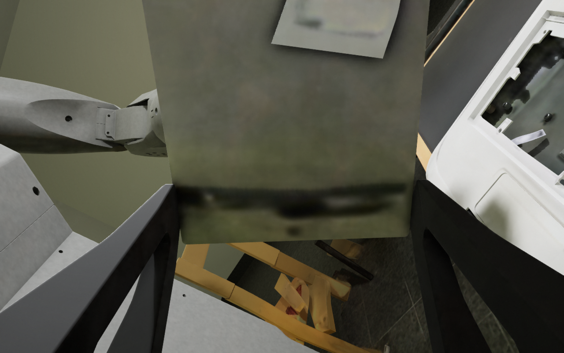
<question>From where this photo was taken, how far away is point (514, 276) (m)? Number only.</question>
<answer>0.080</answer>
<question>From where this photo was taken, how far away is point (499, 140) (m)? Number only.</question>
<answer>0.289</answer>
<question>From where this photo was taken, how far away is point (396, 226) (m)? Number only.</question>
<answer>0.133</answer>
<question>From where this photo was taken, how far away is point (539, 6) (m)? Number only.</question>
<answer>0.308</answer>
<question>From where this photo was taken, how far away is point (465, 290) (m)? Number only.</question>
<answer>1.306</answer>
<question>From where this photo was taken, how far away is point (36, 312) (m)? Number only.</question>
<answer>0.074</answer>
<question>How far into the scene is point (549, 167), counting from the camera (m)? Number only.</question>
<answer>0.261</answer>
